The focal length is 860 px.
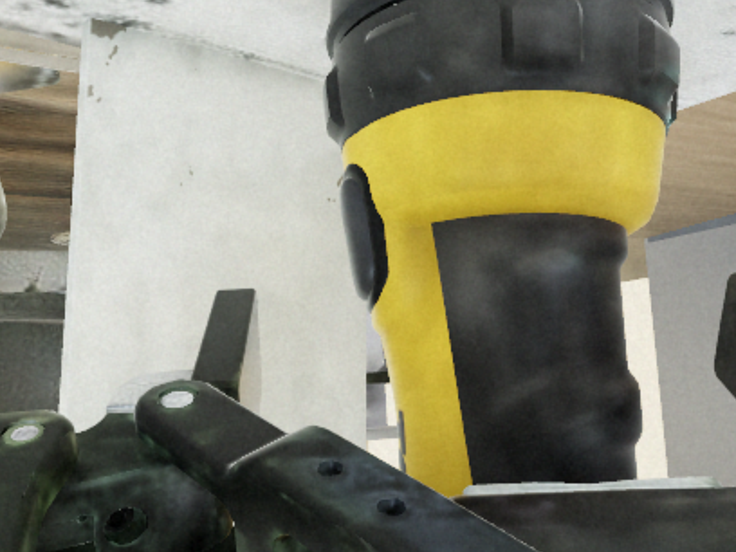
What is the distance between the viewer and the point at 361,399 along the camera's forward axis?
9.40 inches

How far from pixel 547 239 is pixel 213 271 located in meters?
0.099

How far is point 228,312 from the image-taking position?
143 millimetres

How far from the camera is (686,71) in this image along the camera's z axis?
245mm

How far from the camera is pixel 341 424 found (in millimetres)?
233

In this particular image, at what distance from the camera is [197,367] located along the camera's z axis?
0.126 meters

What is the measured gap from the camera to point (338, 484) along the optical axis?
0.286 feet

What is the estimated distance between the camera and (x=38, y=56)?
0.403m

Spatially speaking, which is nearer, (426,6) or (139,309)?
(426,6)

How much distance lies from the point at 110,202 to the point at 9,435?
104 millimetres

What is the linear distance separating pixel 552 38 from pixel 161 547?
3.78 inches

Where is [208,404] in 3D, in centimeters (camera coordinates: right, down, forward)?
(-2.1, 1.7, 11.0)

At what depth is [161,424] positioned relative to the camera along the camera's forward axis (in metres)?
0.106

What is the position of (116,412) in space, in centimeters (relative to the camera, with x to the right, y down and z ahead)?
(-3.6, 1.9, 12.0)

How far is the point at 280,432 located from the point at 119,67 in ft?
0.437

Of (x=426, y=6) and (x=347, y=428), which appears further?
(x=347, y=428)

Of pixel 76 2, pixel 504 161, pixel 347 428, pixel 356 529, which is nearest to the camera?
pixel 356 529

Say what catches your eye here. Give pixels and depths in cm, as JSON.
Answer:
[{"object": "torch", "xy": [471, 152], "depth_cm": 14.1}]
